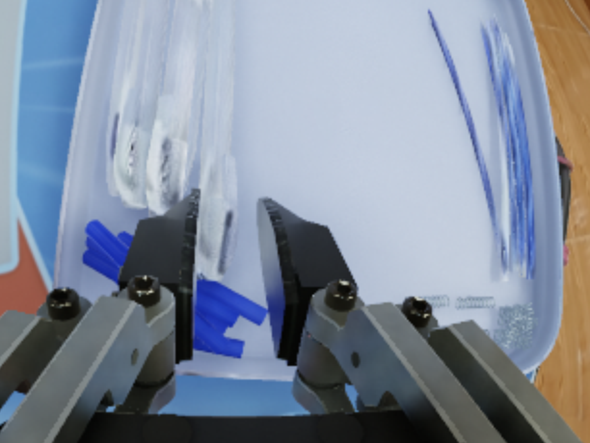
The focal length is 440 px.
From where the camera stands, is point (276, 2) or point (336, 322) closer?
point (336, 322)

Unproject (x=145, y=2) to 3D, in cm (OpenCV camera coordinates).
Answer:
(-5.2, -8.4, 14.4)

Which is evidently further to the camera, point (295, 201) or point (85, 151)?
point (295, 201)

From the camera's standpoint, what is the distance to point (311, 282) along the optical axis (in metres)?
0.081

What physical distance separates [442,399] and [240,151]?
4.71 inches

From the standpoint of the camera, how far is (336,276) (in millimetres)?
84

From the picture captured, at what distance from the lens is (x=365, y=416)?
50 millimetres

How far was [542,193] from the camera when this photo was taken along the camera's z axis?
0.169m

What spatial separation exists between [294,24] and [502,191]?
107 mm

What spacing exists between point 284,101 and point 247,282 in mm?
67

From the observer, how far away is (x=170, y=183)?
0.417ft

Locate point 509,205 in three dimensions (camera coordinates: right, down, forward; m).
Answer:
(0.092, -0.008, 0.171)

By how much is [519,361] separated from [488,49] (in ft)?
0.442

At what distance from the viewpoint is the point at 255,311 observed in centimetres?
13.8

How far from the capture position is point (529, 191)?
0.559 ft

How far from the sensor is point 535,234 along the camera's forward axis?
0.559 feet

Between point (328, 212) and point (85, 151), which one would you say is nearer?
point (85, 151)
